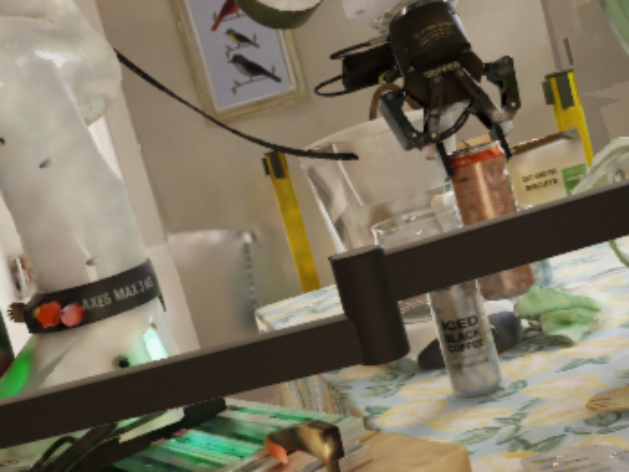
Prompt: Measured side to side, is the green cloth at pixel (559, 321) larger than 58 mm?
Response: yes

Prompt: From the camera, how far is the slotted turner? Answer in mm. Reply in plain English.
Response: The slotted turner lies at roughly 813 mm from the camera.

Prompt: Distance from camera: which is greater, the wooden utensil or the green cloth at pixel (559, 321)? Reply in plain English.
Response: As for the wooden utensil and the green cloth at pixel (559, 321), the farther away is the green cloth.

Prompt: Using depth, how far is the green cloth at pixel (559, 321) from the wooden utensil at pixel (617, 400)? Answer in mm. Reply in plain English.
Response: The estimated distance from the wooden utensil at pixel (617, 400) to the green cloth at pixel (559, 321) is 279 mm.

